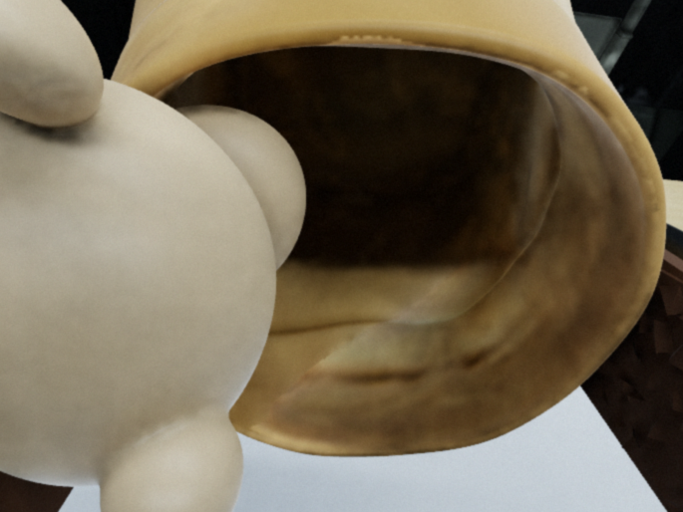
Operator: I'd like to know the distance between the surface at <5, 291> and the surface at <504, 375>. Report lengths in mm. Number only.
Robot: 76
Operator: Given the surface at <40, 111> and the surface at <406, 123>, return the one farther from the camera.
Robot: surface at <406, 123>
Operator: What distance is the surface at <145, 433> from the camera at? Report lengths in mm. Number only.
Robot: 29
